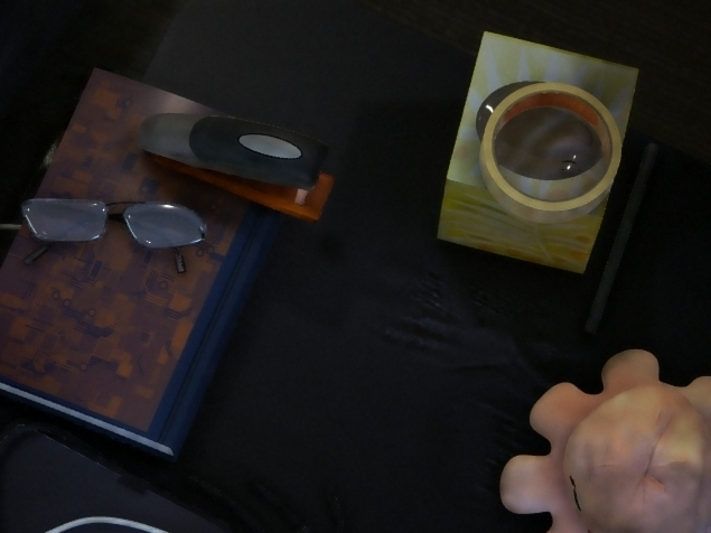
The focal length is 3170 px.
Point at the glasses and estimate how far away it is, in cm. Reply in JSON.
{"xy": [183, 227], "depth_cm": 220.7}
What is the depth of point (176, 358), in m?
2.20
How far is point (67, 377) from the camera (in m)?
2.19
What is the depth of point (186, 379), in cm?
219.6
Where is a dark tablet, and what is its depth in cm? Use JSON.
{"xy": [36, 478], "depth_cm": 221.2}
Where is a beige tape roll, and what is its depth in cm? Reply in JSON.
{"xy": [515, 204], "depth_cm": 212.8}
